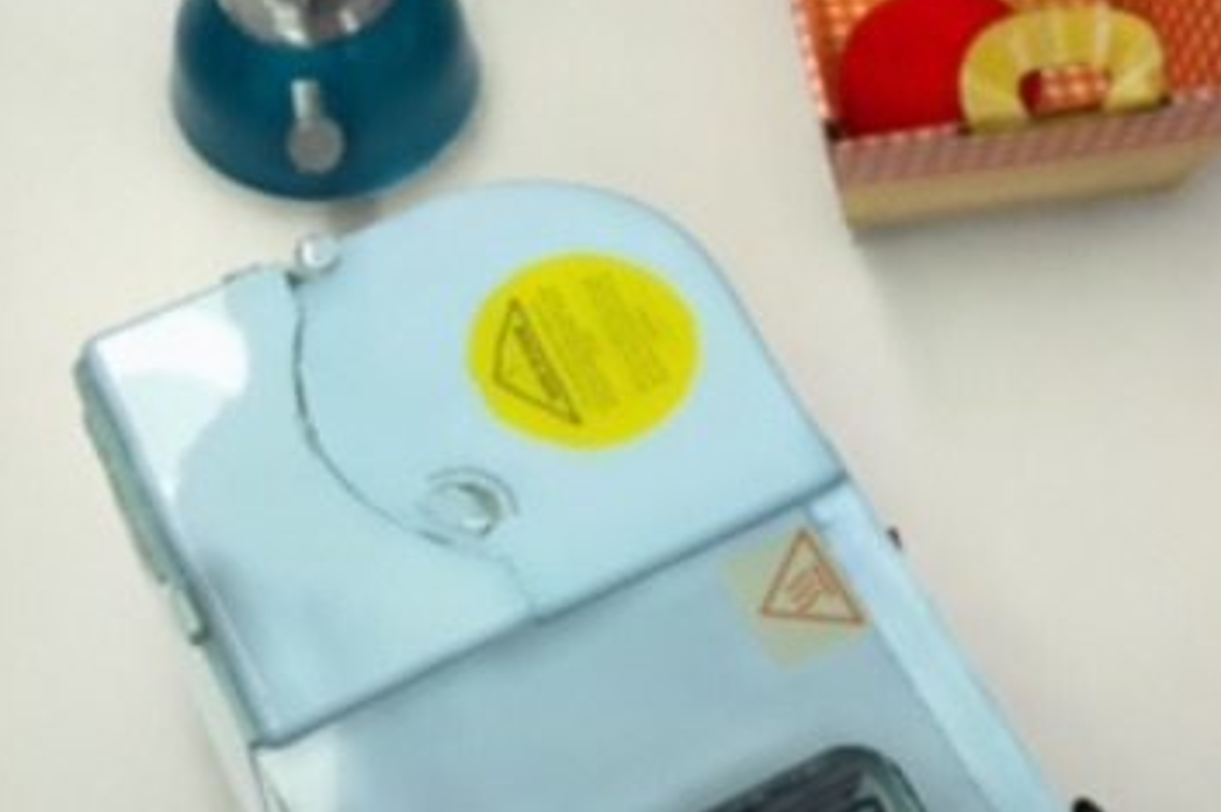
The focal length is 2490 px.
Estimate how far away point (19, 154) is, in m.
0.997
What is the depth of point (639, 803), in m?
0.645
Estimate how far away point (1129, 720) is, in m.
0.885
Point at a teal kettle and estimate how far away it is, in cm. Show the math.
Pixel: (282, 133)
Edges: (166, 80), (478, 42)
Span in pixels = √((478 − 166)² + (80 − 42)²) = 314 px
Actual span ≈ 12.4 cm
Distance from the camera = focal length × actual span ÷ span in pixels = 2490 × 12.4 ÷ 314 = 98.3 cm
